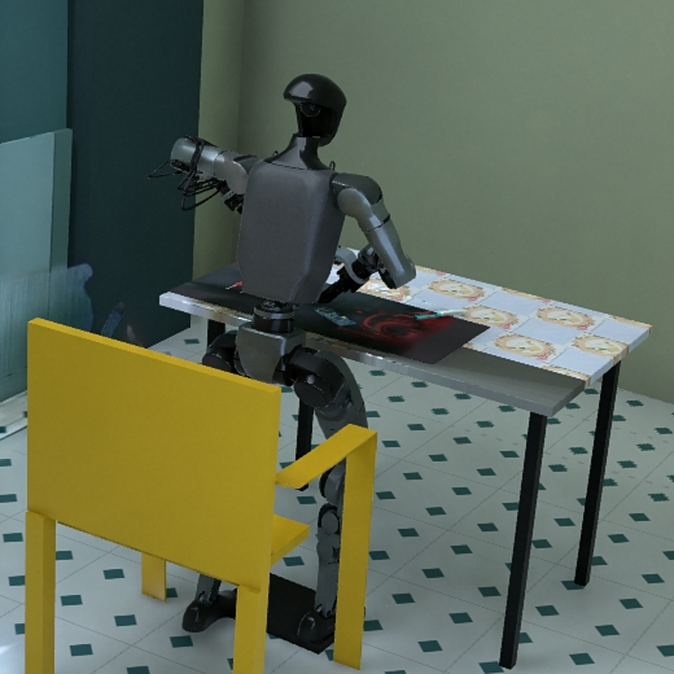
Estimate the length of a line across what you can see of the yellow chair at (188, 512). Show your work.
Physical size: about 72.1 cm
Endpoints: (27, 504), (370, 523)
Apparent size = sqrt((370 - 27)^2 + (523 - 504)^2) = 344 px
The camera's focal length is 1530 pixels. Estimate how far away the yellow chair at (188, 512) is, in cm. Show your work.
Distance from the camera = focal length * physical size / apparent size = 1530 * 72.1 / 344 = 320.7 cm
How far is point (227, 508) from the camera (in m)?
2.902
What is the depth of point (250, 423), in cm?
282.3
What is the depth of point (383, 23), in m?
5.243
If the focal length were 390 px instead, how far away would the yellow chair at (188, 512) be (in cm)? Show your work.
Distance from the camera = focal length * physical size / apparent size = 390 * 72.1 / 344 = 81.7 cm
